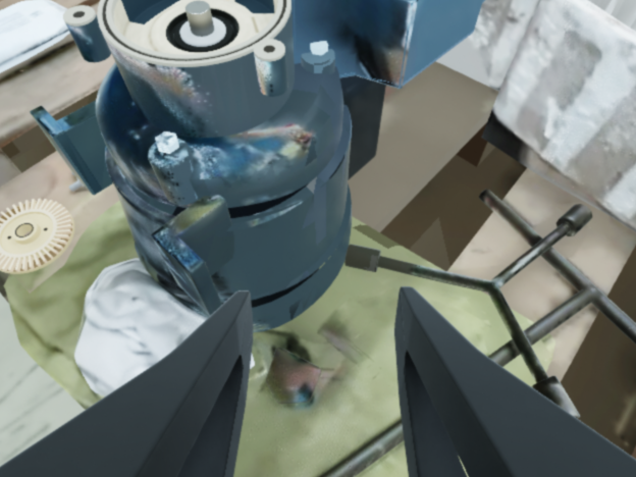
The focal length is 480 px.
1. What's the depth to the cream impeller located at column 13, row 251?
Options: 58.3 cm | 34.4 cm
34.4 cm
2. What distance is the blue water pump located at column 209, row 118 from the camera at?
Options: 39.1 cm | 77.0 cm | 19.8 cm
19.8 cm
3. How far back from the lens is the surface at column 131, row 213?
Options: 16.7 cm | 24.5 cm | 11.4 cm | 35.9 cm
24.5 cm
